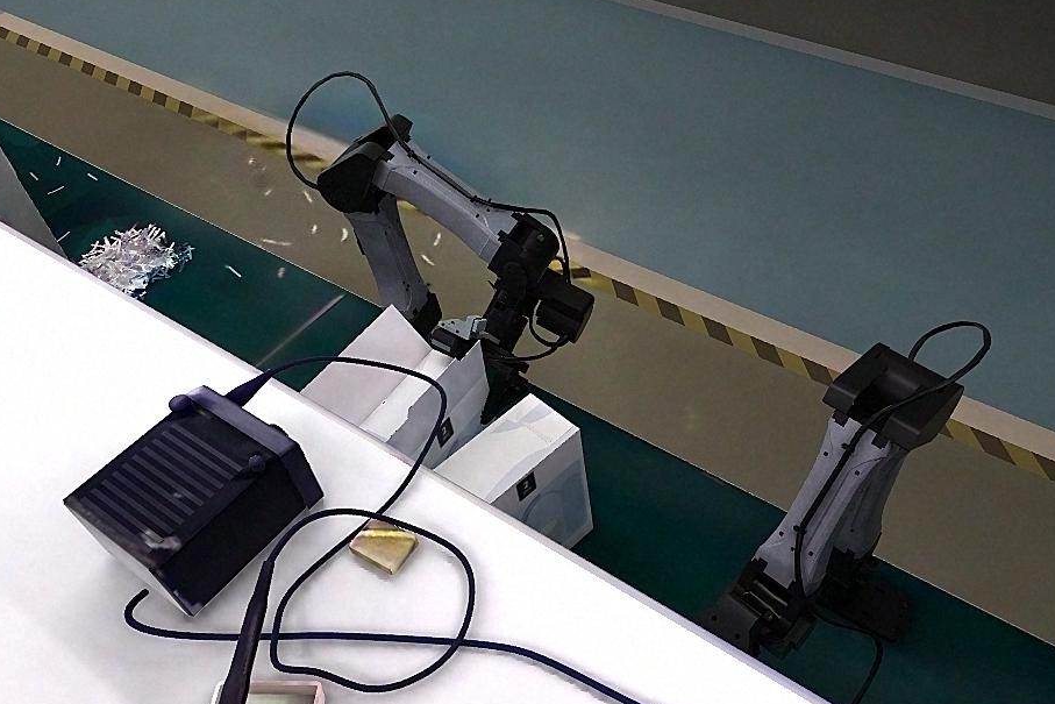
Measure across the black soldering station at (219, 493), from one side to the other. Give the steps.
True size ≈ 12.6 cm
Edge pixels: (155, 424), (267, 545)
Size in the image = √((267 - 155)² + (545 - 424)²) = 165 px
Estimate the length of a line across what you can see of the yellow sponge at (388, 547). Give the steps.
True size ≈ 4.4 cm
Edge pixels: (360, 531), (407, 558)
Size in the image = √((407 - 360)² + (558 - 531)²) = 54 px
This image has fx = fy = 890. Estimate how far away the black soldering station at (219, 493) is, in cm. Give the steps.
Distance = focal length · true size / size in the image = 890 · 12.6 / 165 = 68.0 cm
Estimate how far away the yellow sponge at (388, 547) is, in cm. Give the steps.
Distance = focal length · true size / size in the image = 890 · 4.4 / 54 = 72.5 cm
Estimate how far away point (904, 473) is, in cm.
210.8
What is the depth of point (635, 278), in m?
2.594
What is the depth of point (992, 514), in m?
2.023
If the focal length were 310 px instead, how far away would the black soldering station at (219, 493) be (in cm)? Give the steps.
Distance = focal length · true size / size in the image = 310 · 12.6 / 165 = 23.7 cm
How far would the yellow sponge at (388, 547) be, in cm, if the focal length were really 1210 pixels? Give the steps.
Distance = focal length · true size / size in the image = 1210 · 4.4 / 54 = 98.6 cm
